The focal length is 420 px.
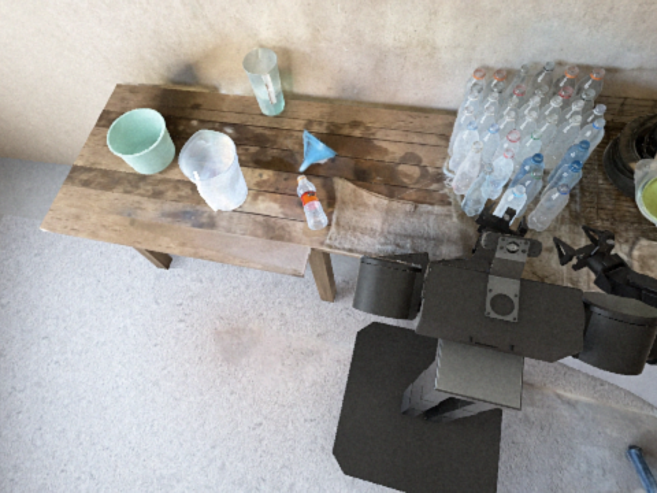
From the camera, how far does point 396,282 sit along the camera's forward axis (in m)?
0.778

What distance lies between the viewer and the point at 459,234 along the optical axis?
54.44 inches

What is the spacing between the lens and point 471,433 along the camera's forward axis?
5.366 feet

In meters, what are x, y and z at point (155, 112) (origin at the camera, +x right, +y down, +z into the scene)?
(-0.631, -0.486, 1.515)

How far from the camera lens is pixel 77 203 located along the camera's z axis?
156.3 cm

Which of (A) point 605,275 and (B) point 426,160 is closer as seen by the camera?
(A) point 605,275

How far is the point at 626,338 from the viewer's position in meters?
0.711

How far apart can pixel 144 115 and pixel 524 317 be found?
1.440 m

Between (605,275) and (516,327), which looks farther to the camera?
(605,275)

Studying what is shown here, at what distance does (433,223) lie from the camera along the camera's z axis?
140.6cm

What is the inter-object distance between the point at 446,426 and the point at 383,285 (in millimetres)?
1128

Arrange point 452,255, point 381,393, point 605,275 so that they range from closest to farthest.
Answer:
1. point 605,275
2. point 452,255
3. point 381,393

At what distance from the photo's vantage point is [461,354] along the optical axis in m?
0.831

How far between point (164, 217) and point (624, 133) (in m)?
1.552

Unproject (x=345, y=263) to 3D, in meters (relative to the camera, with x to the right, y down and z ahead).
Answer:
(0.088, 0.090, 2.232)

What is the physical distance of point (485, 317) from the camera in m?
0.741

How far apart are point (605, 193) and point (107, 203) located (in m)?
1.727

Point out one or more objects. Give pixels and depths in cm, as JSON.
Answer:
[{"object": "white plastic container", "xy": [203, 159], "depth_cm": 142.5}, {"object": "pale green tub", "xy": [130, 138], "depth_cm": 159.3}, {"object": "clear bottle", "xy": [559, 199], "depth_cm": 120.2}]
